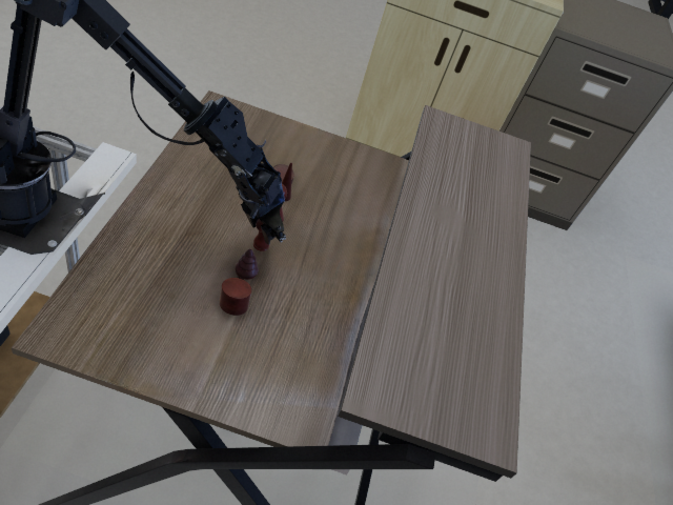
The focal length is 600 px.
Question: How far from the camera would you say the red cylinder at <236, 291> is?
(A) 0.814 m (B) 0.484 m
Answer: (A)

Question: between the purple tiered tree at <242, 267> and pixel <101, 14> which is further from camera
(A) pixel <101, 14> (B) the purple tiered tree at <242, 267>
Answer: (B)

Question: How far back from the lens is pixel <184, 319>?
(A) 3.423 m (B) 7.021 m (C) 1.669 m (D) 0.814 m
Answer: (D)

Question: Depth estimate for pixel <460, 291>, please.
(A) 1.188 m (B) 0.789 m (C) 0.524 m
Answer: (B)

Question: Estimate the distance between the camera and pixel <164, 301>.
(A) 0.518 m (B) 0.825 m
Answer: (B)

